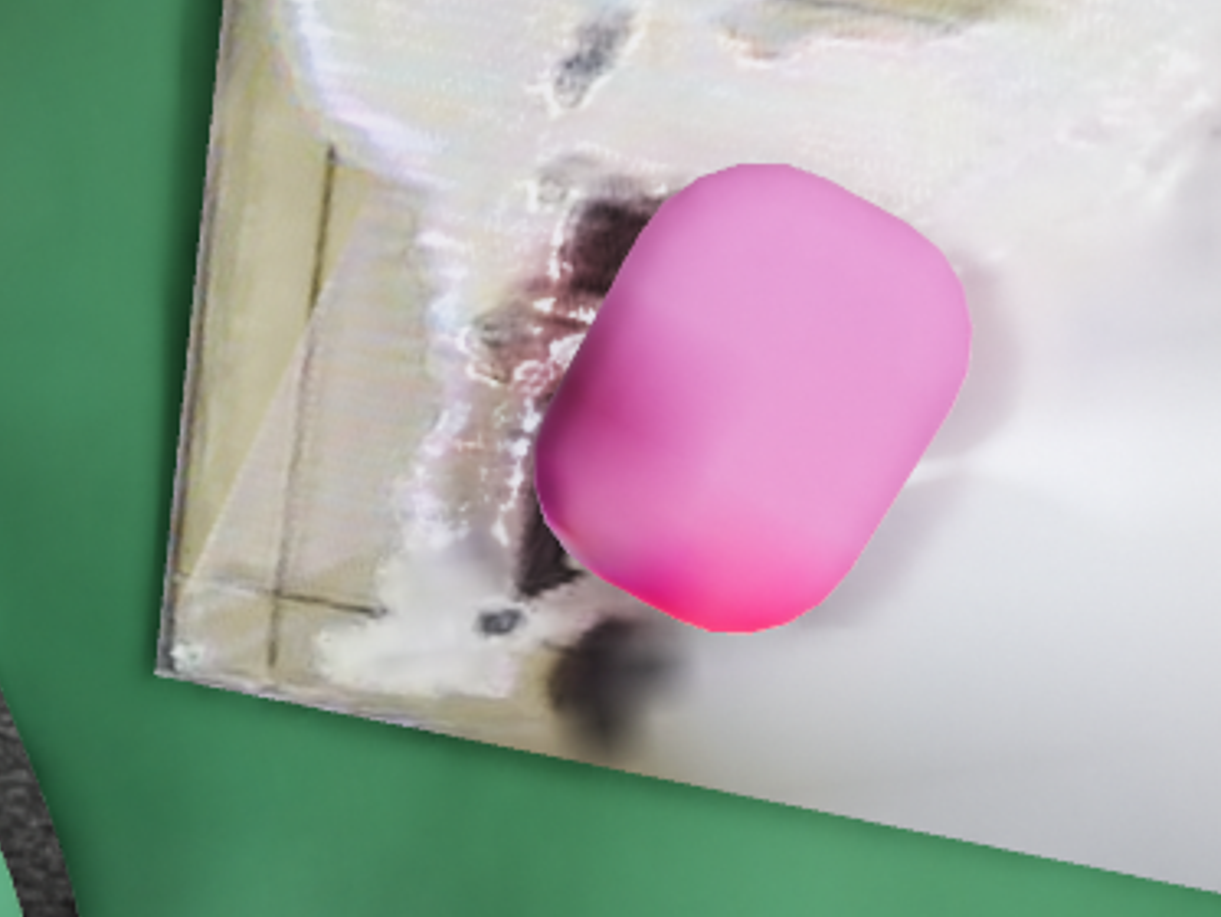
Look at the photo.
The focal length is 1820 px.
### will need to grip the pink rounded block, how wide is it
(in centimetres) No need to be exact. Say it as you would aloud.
eight centimetres

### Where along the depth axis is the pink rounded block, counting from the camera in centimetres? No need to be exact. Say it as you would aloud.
forty centimetres

